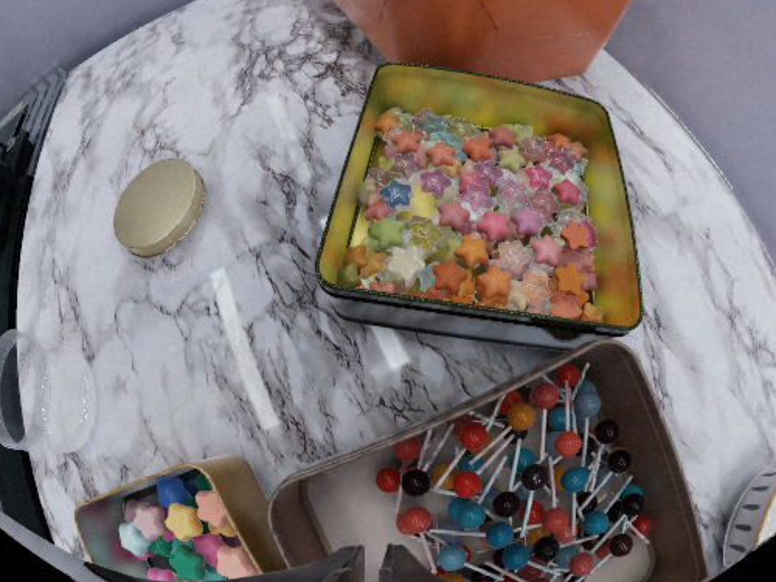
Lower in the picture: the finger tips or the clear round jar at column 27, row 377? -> the finger tips
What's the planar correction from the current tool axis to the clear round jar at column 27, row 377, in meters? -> left by 0.289 meters; down by 0.027 meters
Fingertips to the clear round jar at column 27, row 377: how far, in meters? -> 0.304 meters
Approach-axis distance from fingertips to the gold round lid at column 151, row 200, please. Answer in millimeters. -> 166 millimeters
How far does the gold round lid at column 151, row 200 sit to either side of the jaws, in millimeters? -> left by 184 millimeters
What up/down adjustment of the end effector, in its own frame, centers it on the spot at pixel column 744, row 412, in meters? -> down by 0.057 meters
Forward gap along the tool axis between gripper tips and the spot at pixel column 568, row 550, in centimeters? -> 6.1 centimeters
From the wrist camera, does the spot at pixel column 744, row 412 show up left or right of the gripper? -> right
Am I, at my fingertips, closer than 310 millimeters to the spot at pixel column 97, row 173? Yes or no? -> no
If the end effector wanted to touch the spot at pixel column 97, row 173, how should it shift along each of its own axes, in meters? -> left by 0.296 meters; up by 0.143 meters; forward by 0.204 meters
